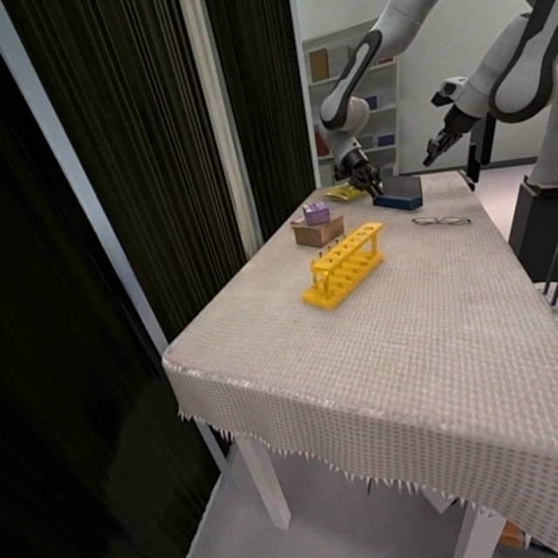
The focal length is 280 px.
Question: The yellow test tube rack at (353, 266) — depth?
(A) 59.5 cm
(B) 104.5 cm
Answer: (A) 59.5 cm

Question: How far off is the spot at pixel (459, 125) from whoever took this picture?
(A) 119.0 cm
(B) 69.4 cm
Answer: (B) 69.4 cm

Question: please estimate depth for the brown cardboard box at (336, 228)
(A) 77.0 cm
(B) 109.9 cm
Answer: (A) 77.0 cm

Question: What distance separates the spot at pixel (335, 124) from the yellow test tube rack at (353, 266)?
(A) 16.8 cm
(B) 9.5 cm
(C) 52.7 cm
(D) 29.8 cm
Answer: (C) 52.7 cm

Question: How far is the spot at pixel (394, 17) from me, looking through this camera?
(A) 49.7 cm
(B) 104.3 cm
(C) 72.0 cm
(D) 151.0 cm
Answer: (C) 72.0 cm

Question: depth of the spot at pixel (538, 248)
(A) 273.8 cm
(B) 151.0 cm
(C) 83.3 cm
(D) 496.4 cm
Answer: (C) 83.3 cm

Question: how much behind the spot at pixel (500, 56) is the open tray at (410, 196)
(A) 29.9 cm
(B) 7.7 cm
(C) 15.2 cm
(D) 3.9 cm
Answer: (A) 29.9 cm

